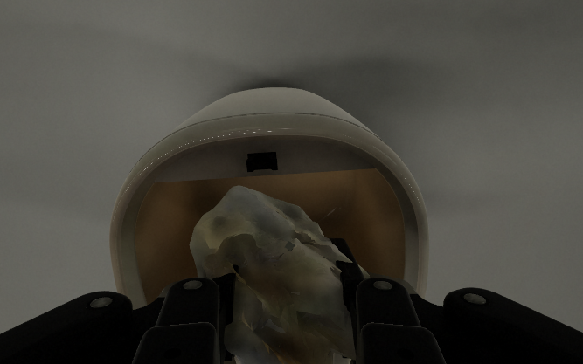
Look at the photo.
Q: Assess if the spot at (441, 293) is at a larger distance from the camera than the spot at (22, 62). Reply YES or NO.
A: YES
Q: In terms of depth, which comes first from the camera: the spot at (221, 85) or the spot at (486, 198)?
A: The closer one is the spot at (221, 85).
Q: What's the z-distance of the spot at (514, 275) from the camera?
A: I'd estimate 31.8 cm.
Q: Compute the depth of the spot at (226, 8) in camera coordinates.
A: The camera is 22.7 cm from the spot at (226, 8).
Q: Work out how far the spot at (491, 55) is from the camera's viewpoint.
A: Looks like 24.7 cm.
